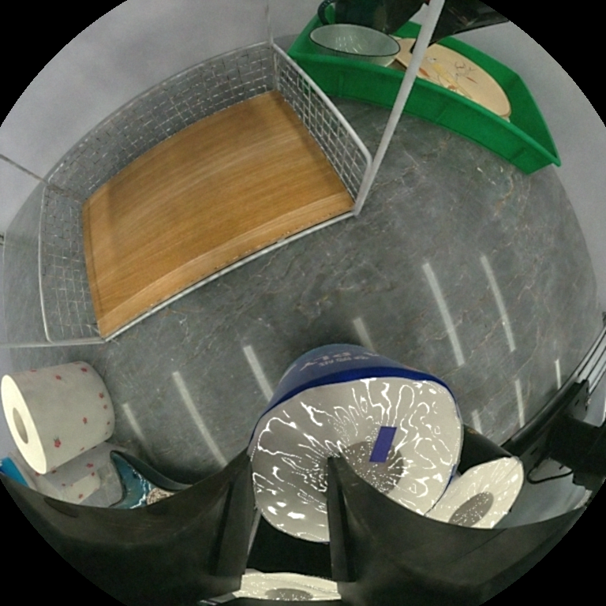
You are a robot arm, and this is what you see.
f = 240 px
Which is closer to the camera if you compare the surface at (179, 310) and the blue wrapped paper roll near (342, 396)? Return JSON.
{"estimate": "blue wrapped paper roll near (342, 396)"}
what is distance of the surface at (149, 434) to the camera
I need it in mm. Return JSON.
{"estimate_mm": 202}
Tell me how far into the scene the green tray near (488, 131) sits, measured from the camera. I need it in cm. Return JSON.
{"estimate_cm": 17.8}
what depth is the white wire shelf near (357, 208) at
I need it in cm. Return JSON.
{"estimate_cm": 19.1}
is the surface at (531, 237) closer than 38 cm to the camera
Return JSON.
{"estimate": true}
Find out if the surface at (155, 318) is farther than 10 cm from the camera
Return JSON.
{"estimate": true}
